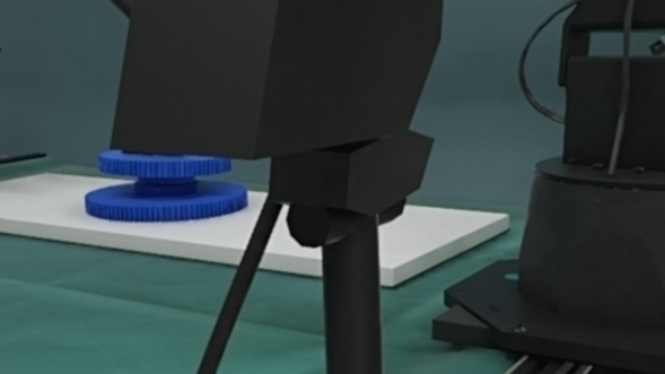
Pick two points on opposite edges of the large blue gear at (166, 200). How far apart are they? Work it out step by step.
True span: about 14.6 cm
Edges: (84, 204), (248, 198)
Span in the image = sqrt((248 - 84)^2 + (204 - 198)^2) = 164 px
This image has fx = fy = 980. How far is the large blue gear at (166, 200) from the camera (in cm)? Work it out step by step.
Depth = focal length * true span / span in the image = 980 * 14.6 / 164 = 87.2 cm
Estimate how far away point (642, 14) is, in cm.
50.8
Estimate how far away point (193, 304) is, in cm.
65.2
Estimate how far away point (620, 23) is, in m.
0.517
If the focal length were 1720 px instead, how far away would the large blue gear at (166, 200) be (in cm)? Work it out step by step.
Depth = focal length * true span / span in the image = 1720 * 14.6 / 164 = 153.1 cm
